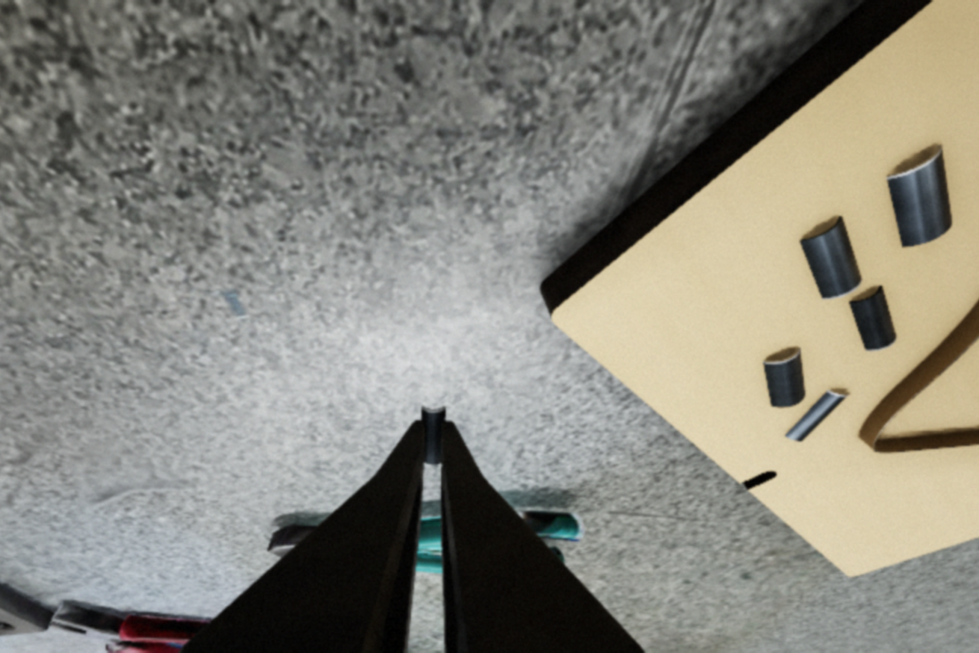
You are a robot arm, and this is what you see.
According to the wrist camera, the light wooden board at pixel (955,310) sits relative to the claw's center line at 3.4 cm up.
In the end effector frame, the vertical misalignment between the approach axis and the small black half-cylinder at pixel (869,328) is 2.8 cm up.
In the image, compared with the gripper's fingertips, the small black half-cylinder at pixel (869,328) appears higher.
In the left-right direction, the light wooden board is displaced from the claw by 15.7 cm right.
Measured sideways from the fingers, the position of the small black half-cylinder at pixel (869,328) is 13.2 cm right.
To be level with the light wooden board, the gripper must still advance 1.6 cm.
